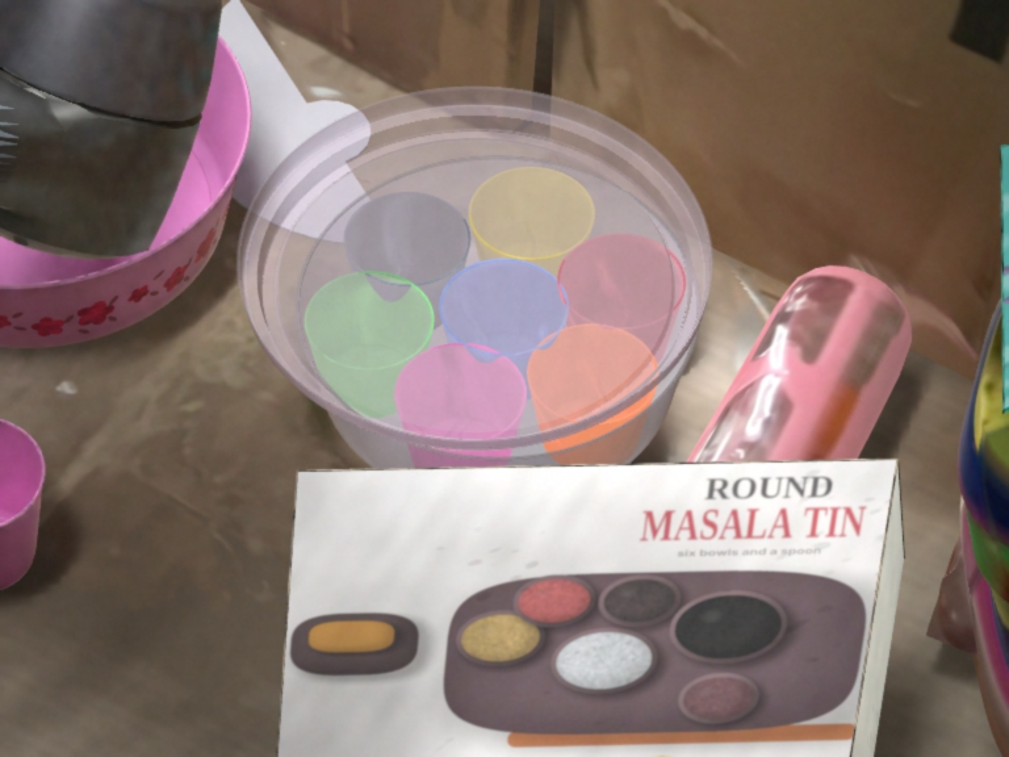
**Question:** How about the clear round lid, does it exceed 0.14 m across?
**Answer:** Yes

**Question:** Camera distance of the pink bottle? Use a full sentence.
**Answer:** The distance from the camera to the pink bottle comes out to 1.82 m.

